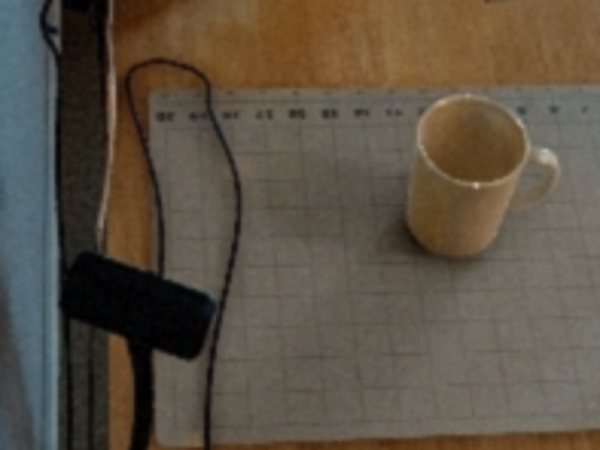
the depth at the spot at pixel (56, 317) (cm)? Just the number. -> 205.5
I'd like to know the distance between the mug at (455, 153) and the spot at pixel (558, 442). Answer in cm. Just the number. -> 22.5
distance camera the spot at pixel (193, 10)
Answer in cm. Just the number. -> 123.4
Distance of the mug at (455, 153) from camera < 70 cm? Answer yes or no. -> no
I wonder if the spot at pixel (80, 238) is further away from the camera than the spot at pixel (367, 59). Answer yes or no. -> yes
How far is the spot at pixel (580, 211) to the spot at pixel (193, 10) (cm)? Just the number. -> 35.2
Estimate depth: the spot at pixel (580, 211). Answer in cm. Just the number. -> 114.1
